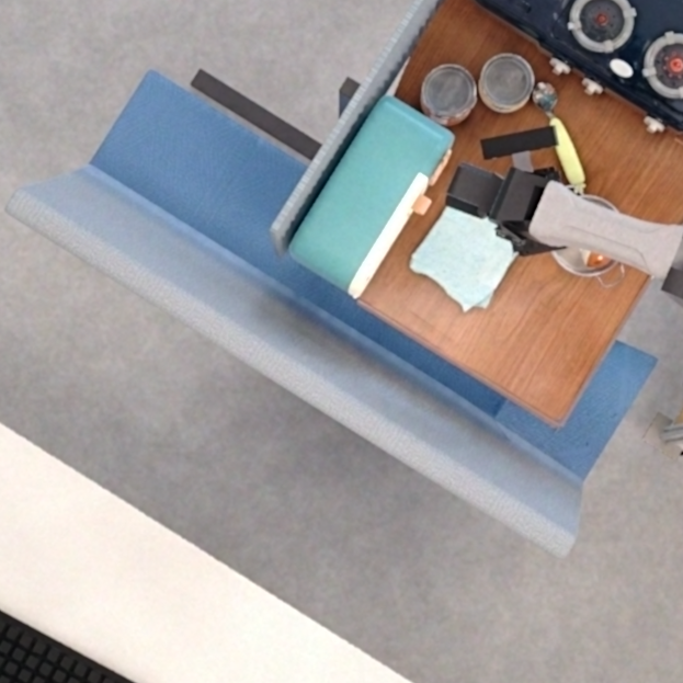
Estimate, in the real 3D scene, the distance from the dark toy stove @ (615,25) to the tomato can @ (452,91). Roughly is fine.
22 centimeters.
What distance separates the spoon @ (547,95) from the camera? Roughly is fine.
364 centimeters.
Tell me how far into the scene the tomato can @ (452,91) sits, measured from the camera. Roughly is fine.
357 centimeters.
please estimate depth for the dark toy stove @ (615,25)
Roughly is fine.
360 centimeters.
